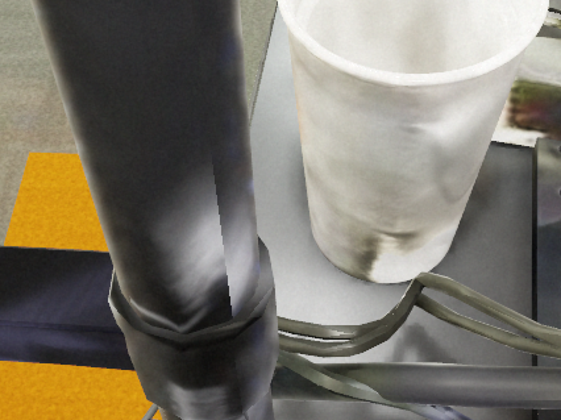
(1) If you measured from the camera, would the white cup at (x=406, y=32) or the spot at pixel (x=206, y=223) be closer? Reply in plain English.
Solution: Looks like the spot at pixel (x=206, y=223).
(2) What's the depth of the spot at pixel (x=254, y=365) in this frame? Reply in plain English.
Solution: 21.1 cm from the camera.
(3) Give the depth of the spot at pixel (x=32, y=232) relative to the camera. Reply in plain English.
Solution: Roughly 148.4 cm.
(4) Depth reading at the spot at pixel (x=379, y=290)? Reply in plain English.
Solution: 42.7 cm, roughly.
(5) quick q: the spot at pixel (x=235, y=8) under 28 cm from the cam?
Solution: yes
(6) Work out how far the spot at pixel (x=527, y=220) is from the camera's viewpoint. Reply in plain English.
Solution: It's about 44.7 cm away.
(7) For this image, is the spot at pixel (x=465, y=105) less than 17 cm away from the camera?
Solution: no
